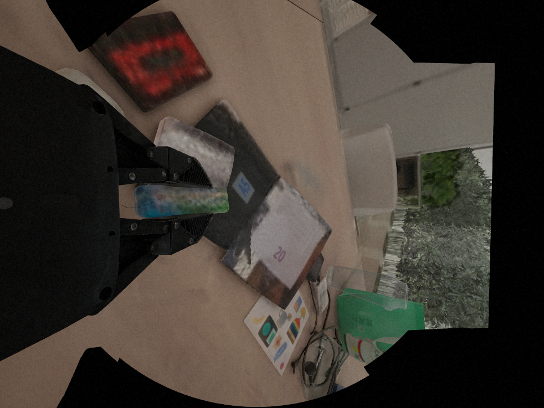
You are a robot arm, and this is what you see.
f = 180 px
### Please report the distance between the lens and the spot at pixel x=132, y=237. Give it in inches. Reply in plain English.
Seen from the camera, the spot at pixel x=132, y=237 lies at a depth of 4.1 inches.

### closer one? the colourful sticker sheet at x=267, y=324 / the clear plastic bottle at x=351, y=284
Reply in plain English.
Between the clear plastic bottle at x=351, y=284 and the colourful sticker sheet at x=267, y=324, the nearer to the camera turns out to be the colourful sticker sheet.

### How far from the clear plastic bottle at x=351, y=284 is the open booklet at x=288, y=225? Give it in inches. Reply in plain English.
Measured in 3D, the distance from the open booklet at x=288, y=225 to the clear plastic bottle at x=351, y=284 is 12.4 inches.

### From the colourful sticker sheet at x=267, y=324, how far is the spot at pixel x=272, y=255? Give it in inches. Reply in plain English.
Between the colourful sticker sheet at x=267, y=324 and the spot at pixel x=272, y=255, the distance is 5.9 inches.

### Who is nearer to the camera, the open booklet at x=288, y=225 or the spot at pixel x=1, y=305? Reply in plain English.
Of the two, the open booklet at x=288, y=225 and the spot at pixel x=1, y=305, the one nearest the camera is the spot at pixel x=1, y=305.

